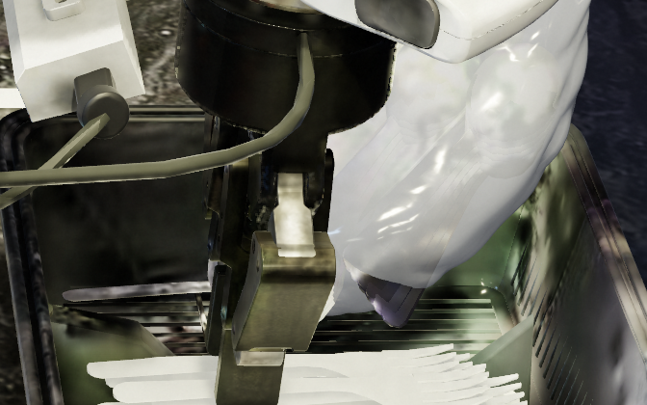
distance from camera to the disposable fork @ <396, 387> in m?
=> 1.27
does the camera sit more than 0.8 meters from the surface at <136, 377>
True or false?
=> true
What depth would a depth sensor at the camera report for the surface at <427, 10> in m?
=> 1.10
What's the depth to the surface at <309, 380> in m?
=> 1.27
Depth-wise, which is further back, the surface at <452, 301> or the surface at <392, 49>?
=> surface at <452, 301>
how about the surface at <126, 352>, is it farther than 0.52 meters from the camera
True or false?
=> true
Depth to the surface at <90, 233>, please. Answer in m.
=> 1.39
Measure how far the surface at <427, 10> and the disposable fork @ <396, 387> are from each other. Answer in m.
=> 0.22
